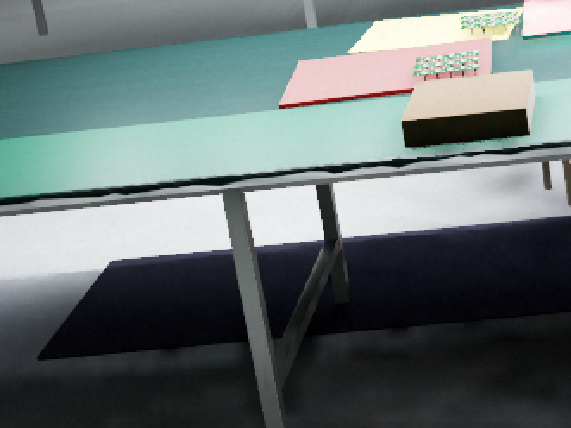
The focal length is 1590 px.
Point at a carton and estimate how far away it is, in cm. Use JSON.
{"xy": [421, 118], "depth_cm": 327.4}
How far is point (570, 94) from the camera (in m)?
3.51
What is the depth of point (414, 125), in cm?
327.4
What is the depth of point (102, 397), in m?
4.03
